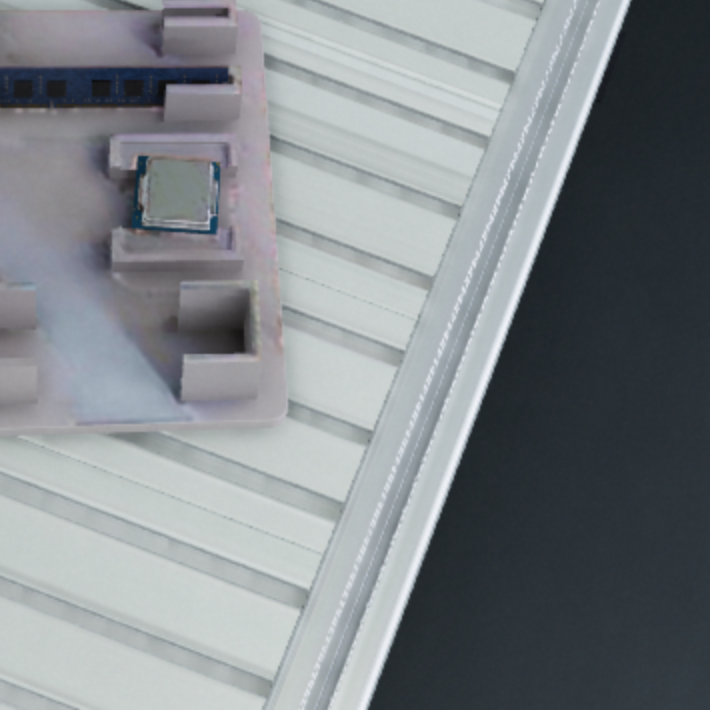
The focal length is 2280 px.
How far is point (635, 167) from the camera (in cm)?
202.2
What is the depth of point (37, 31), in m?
1.055
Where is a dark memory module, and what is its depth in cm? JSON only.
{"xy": [117, 79], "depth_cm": 102.2}
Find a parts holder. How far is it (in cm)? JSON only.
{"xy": [67, 319], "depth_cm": 98.4}
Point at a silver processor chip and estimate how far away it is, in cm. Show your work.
Position in the image: (175, 193)
Edge pixels: (134, 192), (217, 198)
Apparent size = sqrt((217 - 134)^2 + (198 - 192)^2) = 83 px
Actual size: about 3.7 cm
Distance = focal length * actual size / apparent size = 2280 * 3.7 / 83 = 101.6 cm
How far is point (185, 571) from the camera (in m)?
0.941
